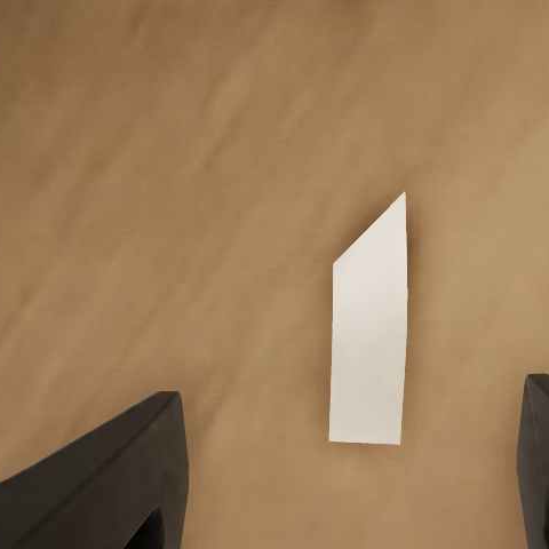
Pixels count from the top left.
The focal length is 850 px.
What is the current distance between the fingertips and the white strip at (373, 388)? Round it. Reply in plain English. The gap between the jaw tips and the white strip at (373, 388) is about 3 cm.
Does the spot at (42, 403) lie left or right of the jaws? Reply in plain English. Horizontally, the spot at (42, 403) is offset from the gripper to the left.
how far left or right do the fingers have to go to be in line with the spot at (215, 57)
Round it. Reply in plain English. In the left-right direction, the spot at (215, 57) is displaced from the claw by 2 cm left.
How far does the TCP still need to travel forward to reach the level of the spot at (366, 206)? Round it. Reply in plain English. Moving straight along its axis, the tool tip reaches the level of the spot at (366, 206) after 4 cm.
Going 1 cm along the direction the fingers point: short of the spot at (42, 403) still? Yep
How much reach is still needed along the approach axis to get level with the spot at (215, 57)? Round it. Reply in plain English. Ignoring sideways offset, the spot at (215, 57) is ahead of the fingertips along the tool axis by 6 cm.
